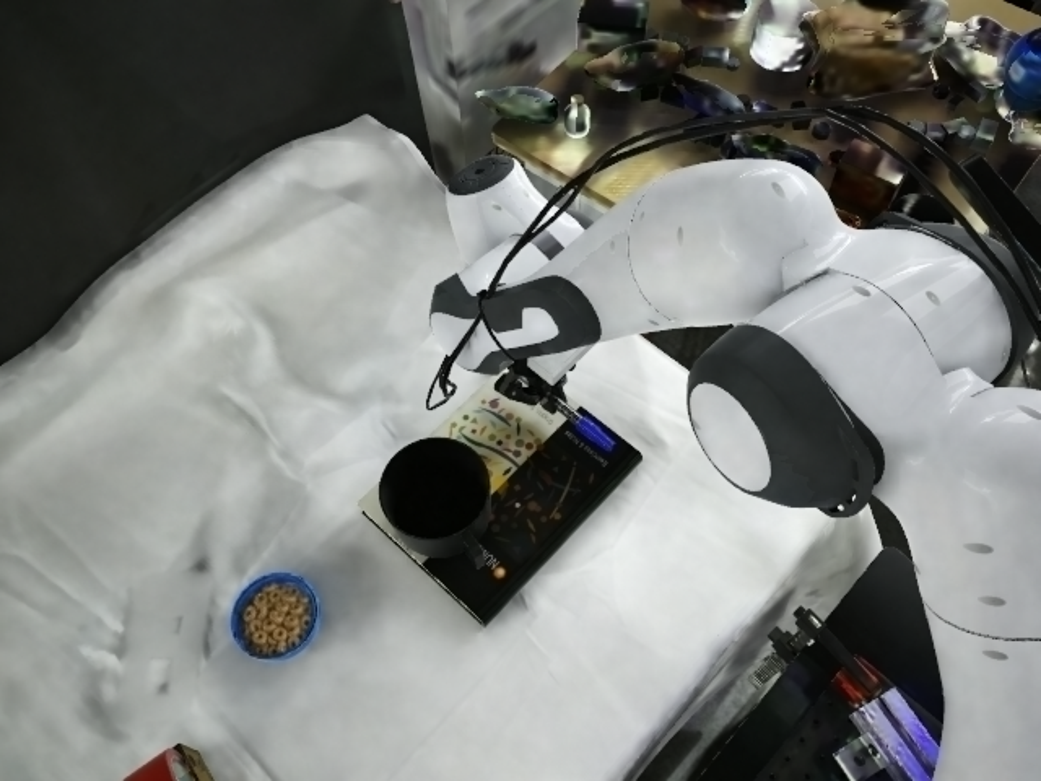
Q: Hey, how wide's the blue bowl at (293,615), in centimeters? Leave out the unit.
A: 10.4
Q: I'm curious how wide the black cup at (451,501) is. (in centimeters) Leave out the unit.
A: 12.8
Q: I want to know how far the blue bowl at (293,615) is from the camera. (in centimeters) Leave out the unit.
A: 105.0
